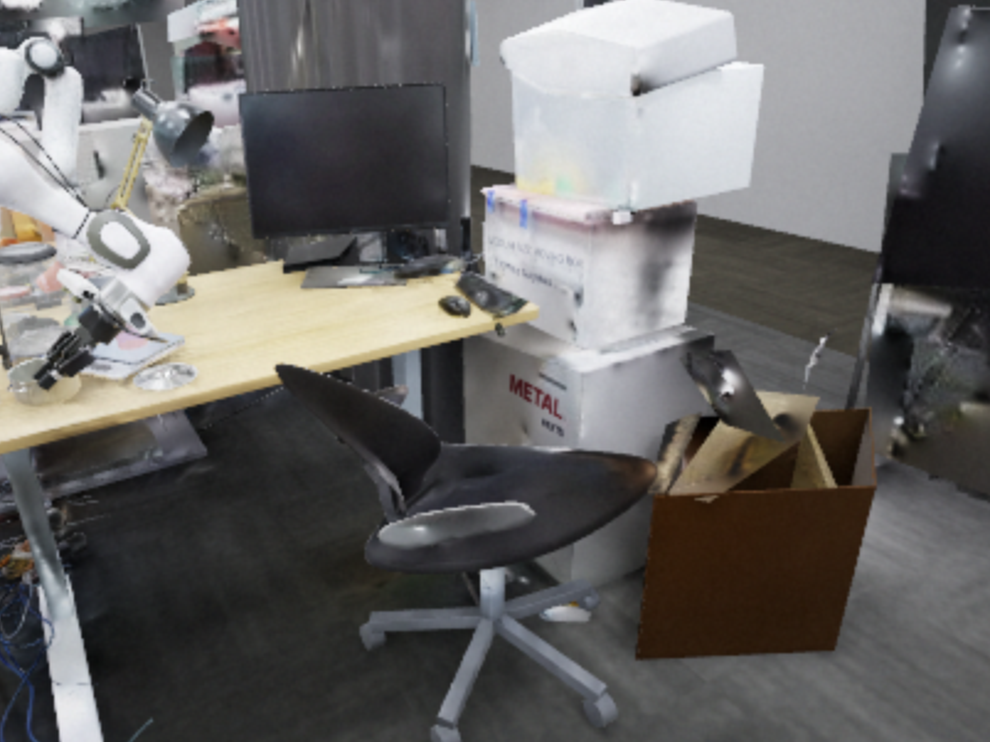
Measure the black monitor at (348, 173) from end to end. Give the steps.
Actual span ≈ 50.3 cm
Edges: (246, 179), (447, 169)
Span in the image = √((447 − 246)² + (179 − 169)²) = 201 px
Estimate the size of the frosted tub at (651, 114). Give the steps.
Actual span ≈ 56.0 cm
Edges: (515, 124), (760, 92)
Span in the image = √((760 − 515)² + (124 − 92)²) = 247 px
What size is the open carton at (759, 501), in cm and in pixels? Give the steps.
Actual span ≈ 62.8 cm
Edges: (722, 655), (785, 394)
Span in the image = √((785 − 722)² + (655 − 394)²) = 268 px
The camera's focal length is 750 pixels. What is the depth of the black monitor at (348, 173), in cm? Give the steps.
Distance = focal length × actual span ÷ span in the image = 750 × 50.3 ÷ 201 = 187.7 cm
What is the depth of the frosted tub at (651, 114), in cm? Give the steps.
Distance = focal length × actual span ÷ span in the image = 750 × 56.0 ÷ 247 = 170.0 cm
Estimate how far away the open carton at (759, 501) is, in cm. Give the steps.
Distance = focal length × actual span ÷ span in the image = 750 × 62.8 ÷ 268 = 175.7 cm
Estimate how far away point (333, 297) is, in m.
1.86
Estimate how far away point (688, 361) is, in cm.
166.9
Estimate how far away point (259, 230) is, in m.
1.90
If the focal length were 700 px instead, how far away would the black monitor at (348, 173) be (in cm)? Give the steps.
Distance = focal length × actual span ÷ span in the image = 700 × 50.3 ÷ 201 = 175.2 cm
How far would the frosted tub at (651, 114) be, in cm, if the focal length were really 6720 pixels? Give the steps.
Distance = focal length × actual span ÷ span in the image = 6720 × 56.0 ÷ 247 = 1523.6 cm
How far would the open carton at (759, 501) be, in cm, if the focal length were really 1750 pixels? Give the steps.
Distance = focal length × actual span ÷ span in the image = 1750 × 62.8 ÷ 268 = 410.1 cm
